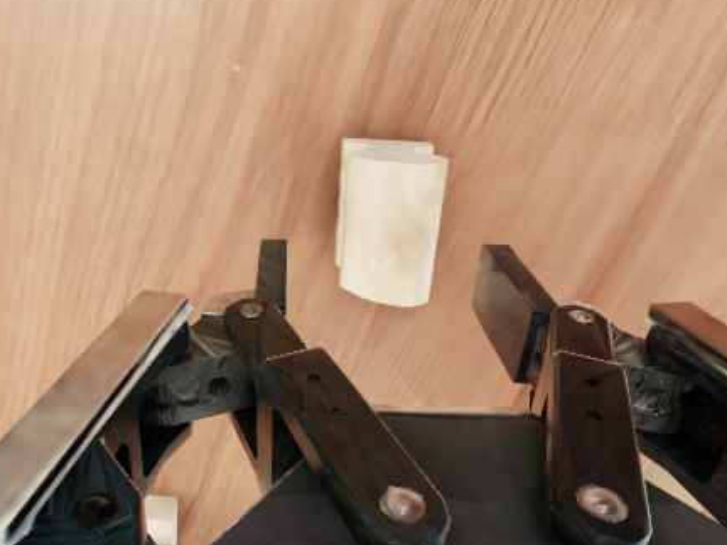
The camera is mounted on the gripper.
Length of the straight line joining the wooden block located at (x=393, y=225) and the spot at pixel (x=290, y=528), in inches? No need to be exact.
Best guess: 5 in.
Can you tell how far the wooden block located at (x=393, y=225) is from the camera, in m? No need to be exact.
The camera is 0.18 m from the wooden block located at (x=393, y=225).
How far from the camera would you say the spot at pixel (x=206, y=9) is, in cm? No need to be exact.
Maybe 18 cm.
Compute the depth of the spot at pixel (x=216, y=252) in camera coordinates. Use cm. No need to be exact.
Roughly 21 cm.
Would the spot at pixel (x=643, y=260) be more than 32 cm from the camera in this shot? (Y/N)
N
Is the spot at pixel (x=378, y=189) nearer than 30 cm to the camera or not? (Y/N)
Y
